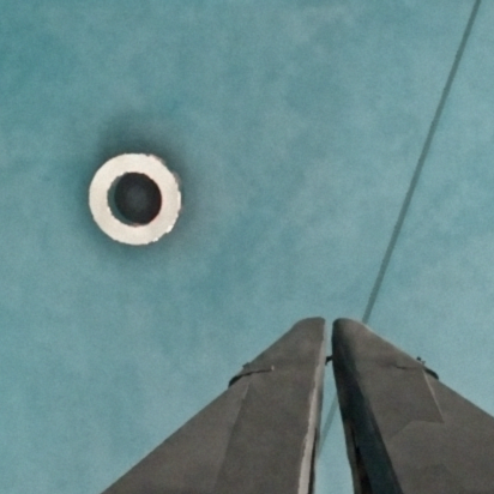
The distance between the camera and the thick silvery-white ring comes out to 23.2 centimetres.
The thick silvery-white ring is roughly 2.6 centimetres across.
